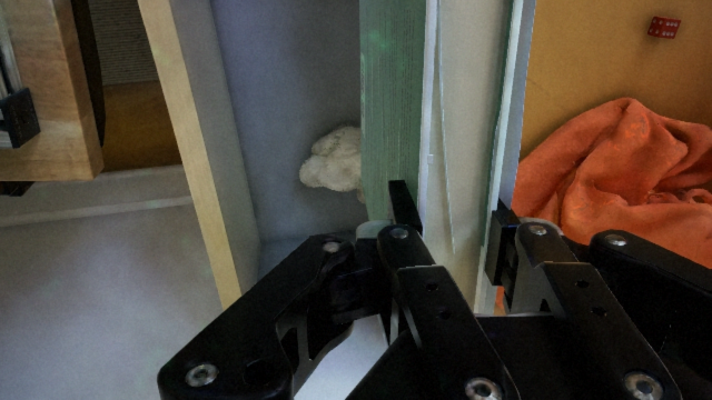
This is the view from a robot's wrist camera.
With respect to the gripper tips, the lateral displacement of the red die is 223 mm right.
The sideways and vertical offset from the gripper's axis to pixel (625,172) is 213 mm right and 79 mm down.
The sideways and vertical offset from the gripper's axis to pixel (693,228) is 251 mm right and 109 mm down.
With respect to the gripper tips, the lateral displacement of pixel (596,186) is 191 mm right.
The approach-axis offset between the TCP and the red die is 232 mm.
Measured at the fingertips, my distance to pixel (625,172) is 313 mm.
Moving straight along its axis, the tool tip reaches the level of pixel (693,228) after 169 mm.
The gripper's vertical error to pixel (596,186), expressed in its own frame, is 92 mm down.
